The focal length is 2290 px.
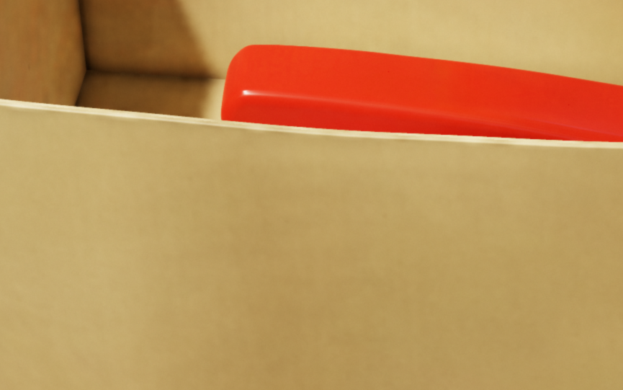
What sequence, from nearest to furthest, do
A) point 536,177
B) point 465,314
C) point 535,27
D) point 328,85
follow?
point 536,177, point 465,314, point 328,85, point 535,27

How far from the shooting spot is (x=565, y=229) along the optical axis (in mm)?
399

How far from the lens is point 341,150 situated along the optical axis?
0.392m

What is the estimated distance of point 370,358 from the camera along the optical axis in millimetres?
429

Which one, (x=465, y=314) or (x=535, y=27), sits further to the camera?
(x=535, y=27)

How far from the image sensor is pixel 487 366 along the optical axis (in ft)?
1.400

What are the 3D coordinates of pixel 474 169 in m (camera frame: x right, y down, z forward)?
(0.028, -0.004, 0.392)

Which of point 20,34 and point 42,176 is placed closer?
point 42,176

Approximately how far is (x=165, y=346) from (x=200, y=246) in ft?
0.098

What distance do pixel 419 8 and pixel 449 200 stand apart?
5.92 inches

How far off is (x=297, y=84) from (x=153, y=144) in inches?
3.81

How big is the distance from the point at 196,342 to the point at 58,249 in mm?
33

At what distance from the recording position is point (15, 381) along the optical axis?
1.475 ft

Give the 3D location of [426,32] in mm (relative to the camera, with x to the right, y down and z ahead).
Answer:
(27, -39, 544)

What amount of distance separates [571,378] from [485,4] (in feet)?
0.447

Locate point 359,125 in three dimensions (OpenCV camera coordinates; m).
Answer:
(0.010, -0.015, 0.491)

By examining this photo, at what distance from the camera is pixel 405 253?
407 mm

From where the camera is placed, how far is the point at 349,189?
39.8 centimetres

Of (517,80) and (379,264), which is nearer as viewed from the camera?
(379,264)

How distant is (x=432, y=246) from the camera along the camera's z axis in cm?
40.6

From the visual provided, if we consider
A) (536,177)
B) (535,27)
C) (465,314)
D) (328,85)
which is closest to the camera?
(536,177)

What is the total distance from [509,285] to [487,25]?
0.142m

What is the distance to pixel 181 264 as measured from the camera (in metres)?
0.418
